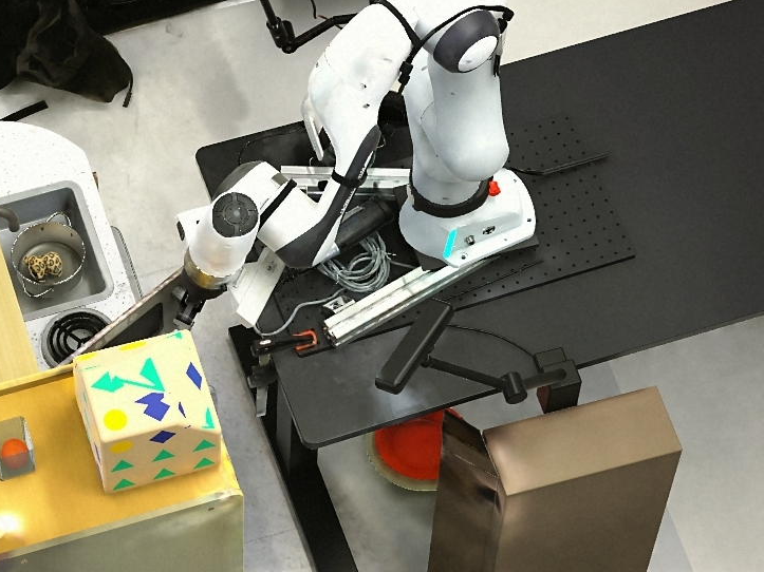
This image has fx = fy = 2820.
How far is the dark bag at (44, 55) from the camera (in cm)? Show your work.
Real size ≈ 17.6 cm
Endpoints: (17, 75), (88, 26)
Size in pixels = √((88 − 17)² + (75 − 26)²) = 86 px
Distance = focal length × real size ÷ size in pixels = 2820 × 17.6 ÷ 86 = 577.1 cm
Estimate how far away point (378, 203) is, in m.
4.684
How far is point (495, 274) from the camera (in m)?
4.680
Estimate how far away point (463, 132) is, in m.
4.309
